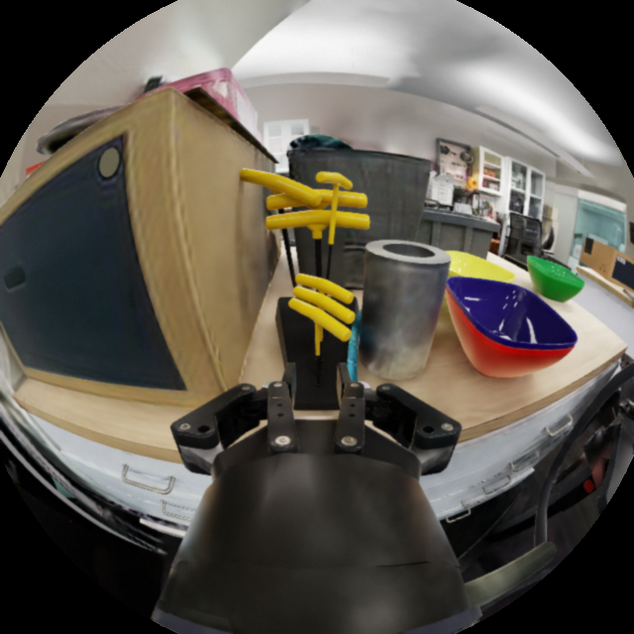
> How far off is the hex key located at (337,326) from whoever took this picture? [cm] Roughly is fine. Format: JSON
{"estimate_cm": 19}
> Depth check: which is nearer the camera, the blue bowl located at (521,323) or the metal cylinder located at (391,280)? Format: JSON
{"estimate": "metal cylinder"}
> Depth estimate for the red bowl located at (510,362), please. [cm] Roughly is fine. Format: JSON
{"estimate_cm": 21}
